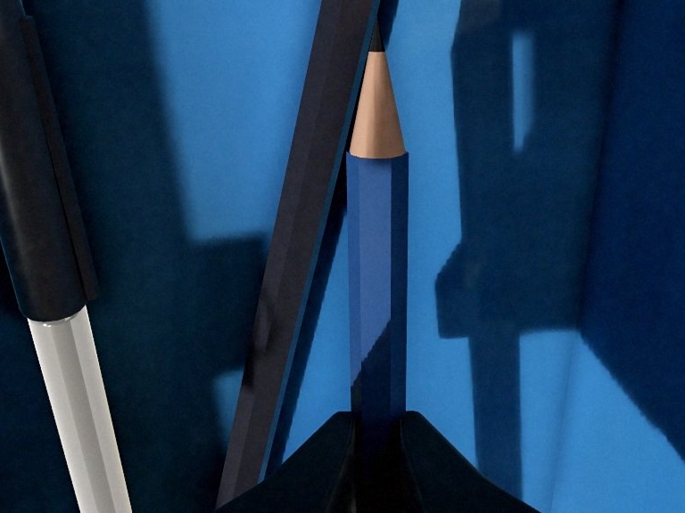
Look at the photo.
Where along the depth axis is the pen @ (x=88, y=448), counting from the camera? Answer in a sentence.
Answer: The distance between the lens and the pen @ (x=88, y=448) is 4.9 in.
From the camera, how far is the blue pencil @ (x=373, y=280)? Answer in a sentence.
Answer: The blue pencil @ (x=373, y=280) sits 3.7 in from the camera.
Which one is farther, camera-wise: point (x=367, y=5) or point (x=482, y=200)? Answer in a sentence.
Answer: For point (x=367, y=5) versus point (x=482, y=200), the deeper object is point (x=482, y=200).
Between point (x=226, y=464) and point (x=673, y=358), which is at greater depth? Answer in a sentence.
Answer: In terms of distance to the camera, between point (x=226, y=464) and point (x=673, y=358) the larger belongs to point (x=226, y=464).
